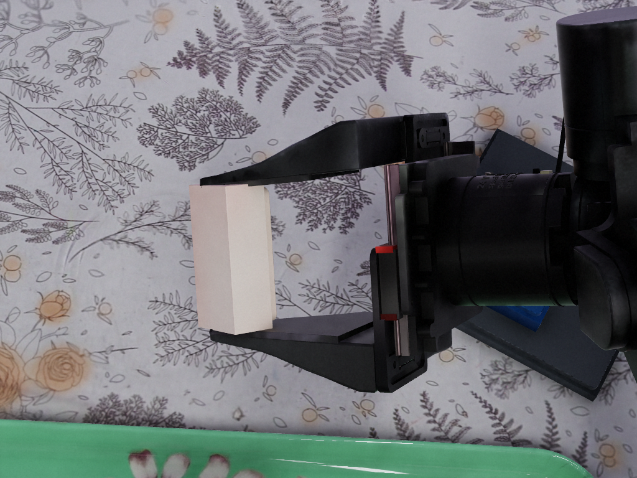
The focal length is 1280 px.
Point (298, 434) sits 73.2 cm from the camera.
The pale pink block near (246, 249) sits 54.7 cm from the camera.
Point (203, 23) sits 83.8 cm from the camera.
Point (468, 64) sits 83.2 cm from the camera.
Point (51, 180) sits 79.1 cm from the camera.
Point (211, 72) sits 82.4 cm from the camera.
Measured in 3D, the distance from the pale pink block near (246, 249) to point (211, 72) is 30.1 cm.
